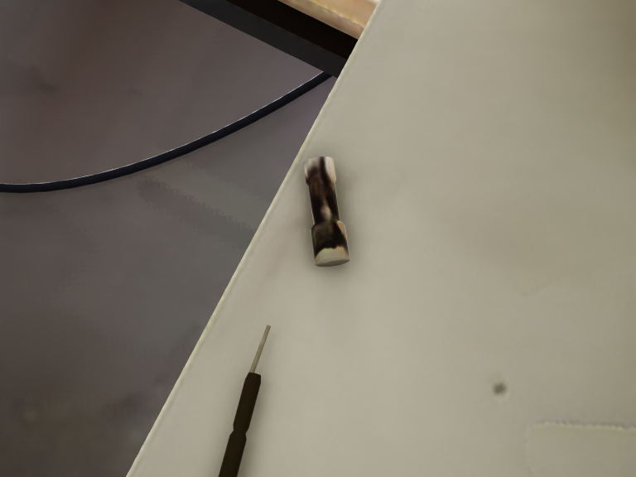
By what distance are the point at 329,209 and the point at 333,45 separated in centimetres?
20.3

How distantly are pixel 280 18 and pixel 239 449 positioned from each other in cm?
26.3

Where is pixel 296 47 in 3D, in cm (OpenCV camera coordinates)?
(-0.9, -8.2, 98.7)

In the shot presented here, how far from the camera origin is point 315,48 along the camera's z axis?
0.973 metres

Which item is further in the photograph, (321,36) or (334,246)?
(321,36)

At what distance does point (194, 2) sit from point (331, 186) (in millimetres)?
244

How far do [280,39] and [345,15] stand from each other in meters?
0.045

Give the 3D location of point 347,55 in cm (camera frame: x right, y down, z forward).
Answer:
(1.2, -7.7, 96.6)

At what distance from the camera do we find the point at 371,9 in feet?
3.126

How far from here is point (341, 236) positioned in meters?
0.775

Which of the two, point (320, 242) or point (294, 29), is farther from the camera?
point (294, 29)

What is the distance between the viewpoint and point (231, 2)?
38.29 inches

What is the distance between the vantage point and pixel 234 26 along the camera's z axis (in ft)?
3.294

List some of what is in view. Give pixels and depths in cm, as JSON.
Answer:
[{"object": "small cylinder", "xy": [325, 214], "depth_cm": 77.6}, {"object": "small dark handled screwdriver", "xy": [237, 453], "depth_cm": 76.4}]

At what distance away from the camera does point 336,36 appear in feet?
3.177

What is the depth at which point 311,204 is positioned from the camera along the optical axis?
0.780 meters

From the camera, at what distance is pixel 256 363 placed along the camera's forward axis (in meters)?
0.773
